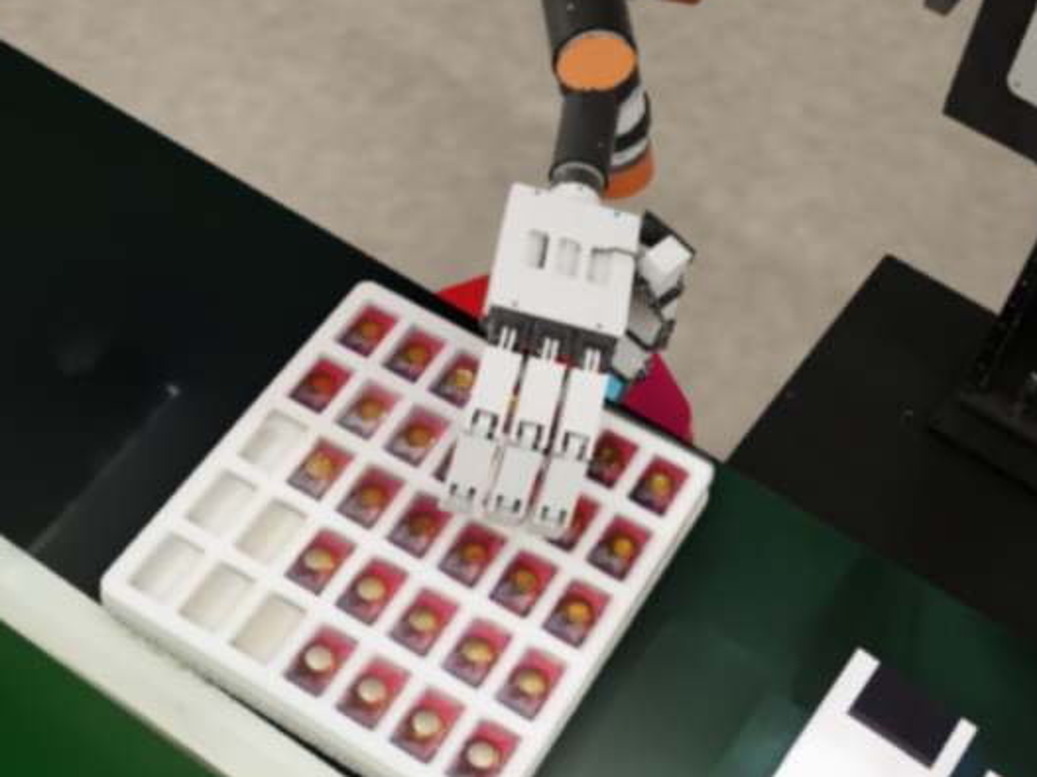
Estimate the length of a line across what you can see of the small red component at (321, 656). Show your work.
Real span ≈ 5.0 cm
Opposite edges: (299, 688), (338, 635)
Span in pixels = √((338 - 299)² + (688 - 635)²) = 66 px
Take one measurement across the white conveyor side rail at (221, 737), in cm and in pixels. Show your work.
Real span ≈ 5.4 cm
Opposite edges: (202, 766), (244, 706)
Span in pixels = √((244 - 202)² + (766 - 706)²) = 73 px
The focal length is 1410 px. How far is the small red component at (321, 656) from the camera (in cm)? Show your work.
Depth = focal length · real span / span in pixels = 1410 · 5.0 / 66 = 106.8 cm
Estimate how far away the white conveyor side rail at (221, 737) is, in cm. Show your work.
Depth = focal length · real span / span in pixels = 1410 · 5.4 / 73 = 104.3 cm
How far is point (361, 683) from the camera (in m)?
1.076
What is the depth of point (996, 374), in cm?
171.4
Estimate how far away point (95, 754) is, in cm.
108.6
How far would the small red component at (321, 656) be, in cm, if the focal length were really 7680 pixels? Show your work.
Depth = focal length · real span / span in pixels = 7680 · 5.0 / 66 = 581.8 cm
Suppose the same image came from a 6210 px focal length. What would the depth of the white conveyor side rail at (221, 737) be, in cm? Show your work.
Depth = focal length · real span / span in pixels = 6210 · 5.4 / 73 = 459.4 cm
